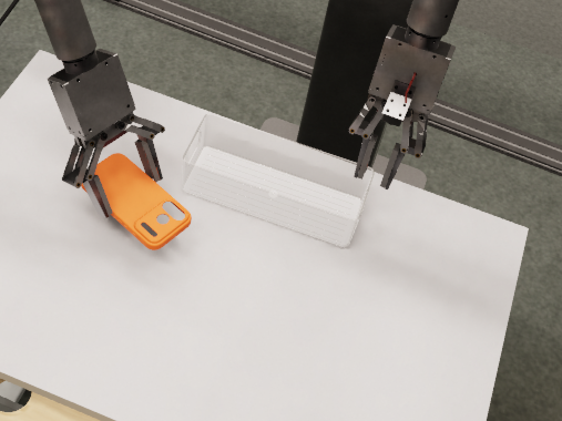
Prompt: What's the camera's distance to pixel (160, 157)? (Unit: meters) Number only.
Response: 1.30

Prompt: the camera and pixel (349, 113) less than 4.1 metres apart? Answer yes or no.
Response: Yes.

Prompt: Quick one: pixel (487, 181) nearer the lens than pixel (55, 205)? Answer yes or no.
Response: No.

Prompt: Work out how far the clear plastic tray at pixel (323, 199) is from the camera's viewpoint. (Unit: meters) Number only.
Response: 1.29

Prompt: Camera-to-pixel (182, 274) range? (Unit: meters) Number only.
Response: 1.19

Prompt: Could you estimate how far the orange phone case at pixel (135, 196) is from the camera? (Unit: meters) Number only.
Response: 1.17

Prompt: If I'm looking through this camera, how far away is pixel (401, 207)? (Unit: meters) Number only.
Response: 1.30

Prompt: How far off is pixel (185, 266) from whoever took this picture? (Unit: meters) Number only.
Response: 1.20

